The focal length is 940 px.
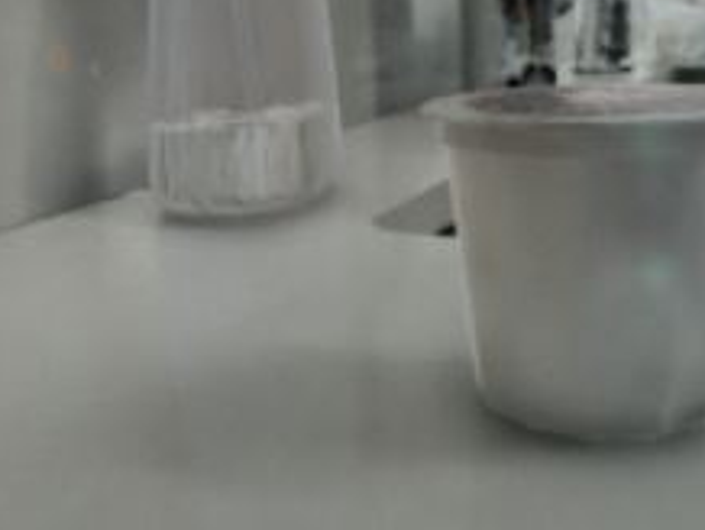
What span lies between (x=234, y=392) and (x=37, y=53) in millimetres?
174

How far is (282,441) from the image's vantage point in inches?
5.65

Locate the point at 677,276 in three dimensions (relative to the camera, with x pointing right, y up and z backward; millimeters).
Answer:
(43, -1, -131)

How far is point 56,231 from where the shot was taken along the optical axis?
11.12 inches

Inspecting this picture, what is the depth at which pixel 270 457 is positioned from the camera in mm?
139

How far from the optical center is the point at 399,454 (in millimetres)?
139

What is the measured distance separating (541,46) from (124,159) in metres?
0.254

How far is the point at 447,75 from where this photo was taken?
1.975 ft

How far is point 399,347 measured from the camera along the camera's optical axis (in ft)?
0.585

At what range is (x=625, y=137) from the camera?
12.2 cm

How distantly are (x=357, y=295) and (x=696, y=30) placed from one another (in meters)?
0.646

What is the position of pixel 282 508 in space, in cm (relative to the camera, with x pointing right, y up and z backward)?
(-0.9, -3.0, -12.5)

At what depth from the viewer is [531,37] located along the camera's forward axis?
0.488 meters
